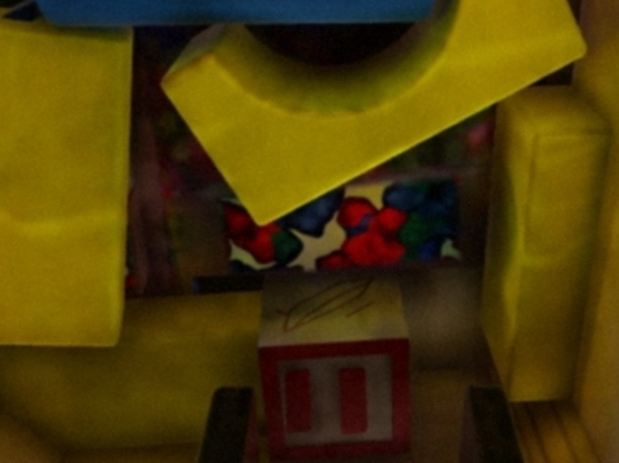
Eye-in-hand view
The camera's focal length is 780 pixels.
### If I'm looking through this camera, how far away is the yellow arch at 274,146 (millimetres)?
The depth is 125 millimetres.

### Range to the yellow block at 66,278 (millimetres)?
Looks like 143 millimetres.

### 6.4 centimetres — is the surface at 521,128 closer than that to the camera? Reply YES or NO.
NO

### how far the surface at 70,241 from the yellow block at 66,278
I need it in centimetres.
Around 0.8 centimetres, point to point.

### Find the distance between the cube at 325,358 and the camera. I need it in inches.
Roughly 6.1 inches from the viewpoint.

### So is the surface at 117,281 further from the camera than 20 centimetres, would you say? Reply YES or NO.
NO

